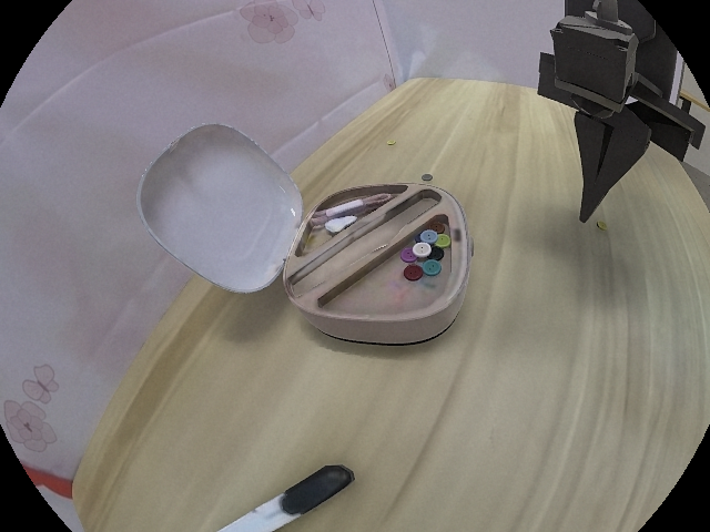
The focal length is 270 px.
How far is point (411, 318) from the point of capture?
127 mm

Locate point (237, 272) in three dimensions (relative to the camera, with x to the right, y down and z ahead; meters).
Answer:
(-0.077, 0.004, 0.165)

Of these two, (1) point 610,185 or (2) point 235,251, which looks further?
(2) point 235,251

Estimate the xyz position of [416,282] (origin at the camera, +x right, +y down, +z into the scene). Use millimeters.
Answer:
(35, 9, 150)

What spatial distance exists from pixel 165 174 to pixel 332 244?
0.400 ft

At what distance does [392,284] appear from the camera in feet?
0.501

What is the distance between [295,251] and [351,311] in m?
0.060

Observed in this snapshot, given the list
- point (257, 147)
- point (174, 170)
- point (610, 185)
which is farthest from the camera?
point (257, 147)

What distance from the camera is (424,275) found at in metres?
0.151

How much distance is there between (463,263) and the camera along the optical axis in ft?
0.457

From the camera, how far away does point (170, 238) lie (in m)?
0.132

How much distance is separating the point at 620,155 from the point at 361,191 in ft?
0.603

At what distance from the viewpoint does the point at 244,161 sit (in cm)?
19.0

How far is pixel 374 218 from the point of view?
0.585 feet

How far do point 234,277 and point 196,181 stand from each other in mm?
73

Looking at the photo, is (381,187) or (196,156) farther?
(381,187)

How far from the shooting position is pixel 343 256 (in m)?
0.175

